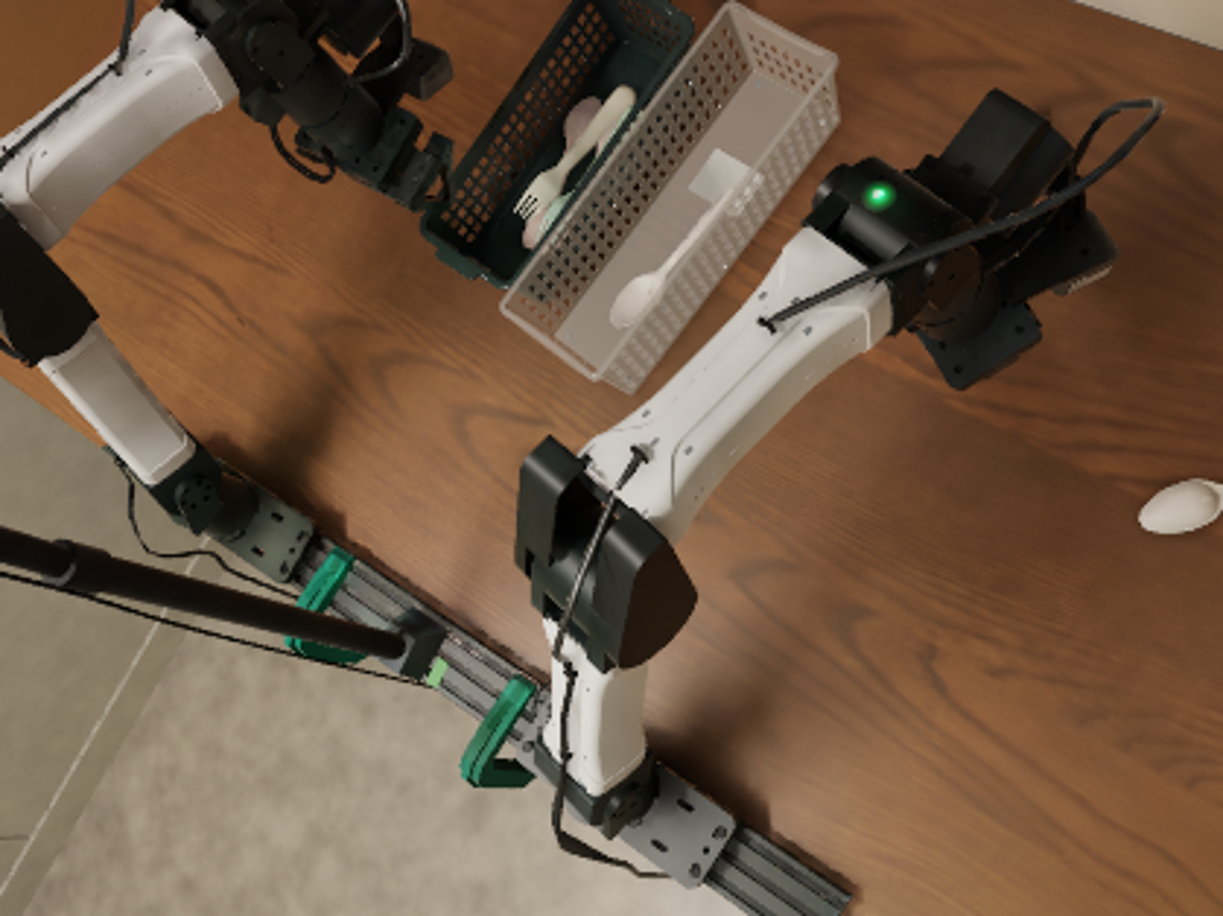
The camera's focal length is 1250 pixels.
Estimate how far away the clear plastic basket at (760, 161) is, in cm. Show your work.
Actual span ~ 34.4 cm
Edges: (559, 358), (800, 38)
Apparent span = sqrt((800 - 559)**2 + (358 - 38)**2) = 401 px
Depth = focal length * actual span / apparent span = 1250 * 34.4 / 401 = 107.2 cm
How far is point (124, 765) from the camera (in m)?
2.211
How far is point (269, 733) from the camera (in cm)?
211.3
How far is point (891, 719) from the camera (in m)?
1.025
